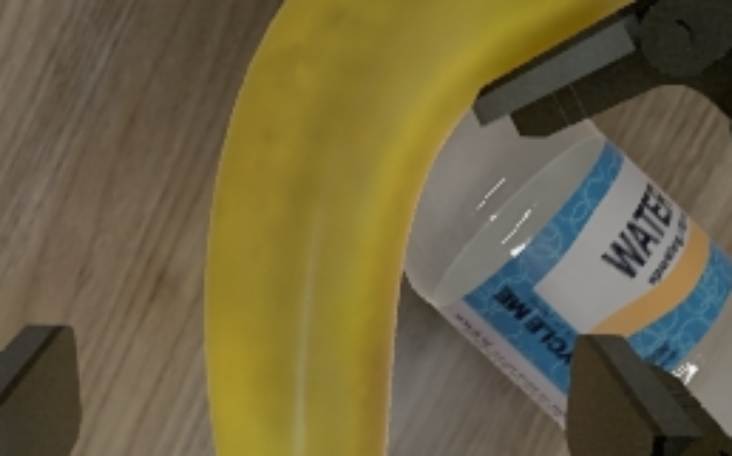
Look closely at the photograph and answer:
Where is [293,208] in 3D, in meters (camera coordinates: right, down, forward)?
(-0.012, -0.003, 0.145)

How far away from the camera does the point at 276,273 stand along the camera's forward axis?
0.480 ft

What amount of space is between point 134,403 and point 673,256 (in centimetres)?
17.4

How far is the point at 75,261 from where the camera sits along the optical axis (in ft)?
0.906

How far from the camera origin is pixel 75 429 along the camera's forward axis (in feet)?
0.470

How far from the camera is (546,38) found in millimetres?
157

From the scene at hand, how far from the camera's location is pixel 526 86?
0.492 ft

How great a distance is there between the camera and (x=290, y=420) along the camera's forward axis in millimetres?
148

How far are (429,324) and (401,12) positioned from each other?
158 millimetres

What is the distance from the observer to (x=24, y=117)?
274mm

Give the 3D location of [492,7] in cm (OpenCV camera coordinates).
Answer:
(2.1, -3.8, 14.8)

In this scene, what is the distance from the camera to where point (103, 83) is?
27.5 centimetres

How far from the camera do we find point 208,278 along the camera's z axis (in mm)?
155

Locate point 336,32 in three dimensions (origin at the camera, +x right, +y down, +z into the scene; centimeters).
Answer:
(-0.5, -3.3, 14.5)
